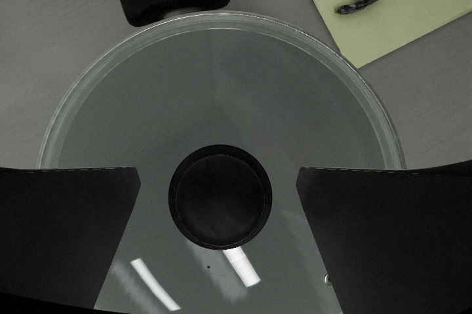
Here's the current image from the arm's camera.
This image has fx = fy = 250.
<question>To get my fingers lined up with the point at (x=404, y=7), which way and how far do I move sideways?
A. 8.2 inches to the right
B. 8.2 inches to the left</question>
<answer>A. 8.2 inches to the right</answer>
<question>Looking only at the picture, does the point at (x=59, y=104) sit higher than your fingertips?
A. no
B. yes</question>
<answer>B. yes</answer>
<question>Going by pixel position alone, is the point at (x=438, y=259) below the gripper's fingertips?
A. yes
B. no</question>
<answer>A. yes</answer>
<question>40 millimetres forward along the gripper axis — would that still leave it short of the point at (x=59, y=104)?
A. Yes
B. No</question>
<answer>A. Yes</answer>
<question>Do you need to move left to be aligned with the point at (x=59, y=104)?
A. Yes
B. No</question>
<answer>A. Yes</answer>
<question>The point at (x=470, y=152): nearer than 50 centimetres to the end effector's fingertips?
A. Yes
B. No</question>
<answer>A. Yes</answer>
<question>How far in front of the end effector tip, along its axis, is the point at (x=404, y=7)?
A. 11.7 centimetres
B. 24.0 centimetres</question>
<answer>B. 24.0 centimetres</answer>
